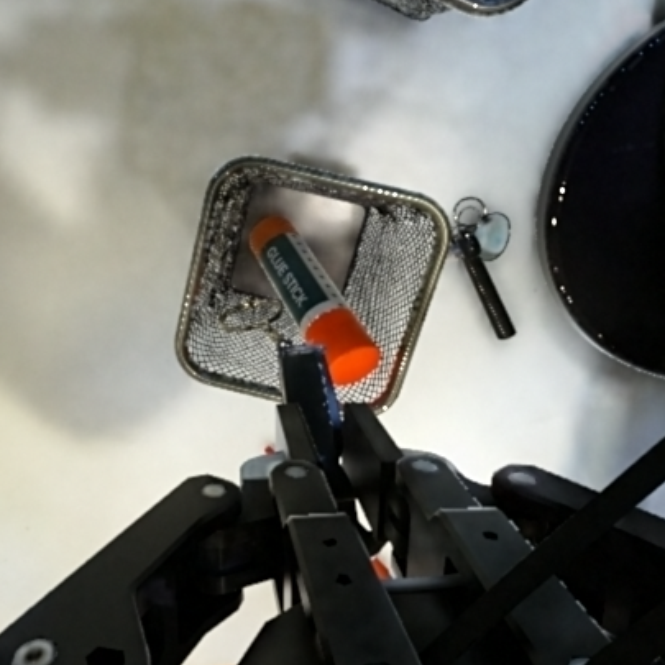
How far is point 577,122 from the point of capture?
317 millimetres

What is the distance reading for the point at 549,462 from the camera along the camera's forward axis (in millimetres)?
401

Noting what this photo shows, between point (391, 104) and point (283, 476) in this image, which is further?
point (391, 104)

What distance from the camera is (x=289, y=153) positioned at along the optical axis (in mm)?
319

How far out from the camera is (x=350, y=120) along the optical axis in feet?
1.041

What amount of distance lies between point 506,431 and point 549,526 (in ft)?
0.868

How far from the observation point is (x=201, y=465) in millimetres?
381

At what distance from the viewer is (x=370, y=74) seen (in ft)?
1.019

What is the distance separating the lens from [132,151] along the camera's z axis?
1.012ft

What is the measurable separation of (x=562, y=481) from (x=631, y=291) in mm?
250

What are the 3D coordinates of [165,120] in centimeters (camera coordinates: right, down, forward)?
(-9.7, -12.1, 30.5)

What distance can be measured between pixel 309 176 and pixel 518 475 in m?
0.134

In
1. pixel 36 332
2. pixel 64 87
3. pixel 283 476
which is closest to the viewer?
pixel 283 476

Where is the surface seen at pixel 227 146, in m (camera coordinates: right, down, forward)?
(-0.062, -0.107, 0.314)

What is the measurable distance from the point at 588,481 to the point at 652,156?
20.4cm

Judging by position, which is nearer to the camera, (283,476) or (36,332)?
(283,476)

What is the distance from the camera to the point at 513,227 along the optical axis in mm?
347
